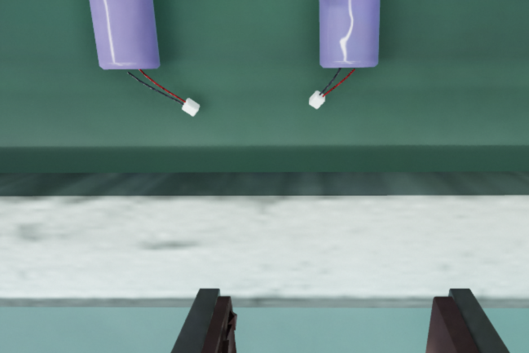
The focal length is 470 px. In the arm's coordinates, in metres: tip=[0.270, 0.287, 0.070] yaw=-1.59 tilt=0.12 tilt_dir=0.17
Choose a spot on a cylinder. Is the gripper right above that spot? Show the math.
Cylinder: pixel (121, 43)
Where the gripper would land: (328, 227)
Error right in the picture ≈ -0.061 m
Error up in the picture ≈ 0.052 m
Picture right, in the arm's axes = (cos(yaw), sin(yaw)) = (cos(-1.59), sin(-1.59)) = (-0.019, -1.000)
Picture up, in the arm's axes = (-sin(yaw), cos(yaw)) = (1.000, -0.019)
Move = error right × picture right + error up × picture up = -0.061 × (-0.019, -1.000) + 0.052 × (1.000, -0.019) = (0.053, 0.060) m
Goal = tip + move = (0.270, 0.287) + (0.053, 0.060) = (0.323, 0.347) m
Length of the move = √(0.053² + 0.060²) = 0.080 m
Lined up (within 0.02 m)? 0.080 ≥ 0.02, so no
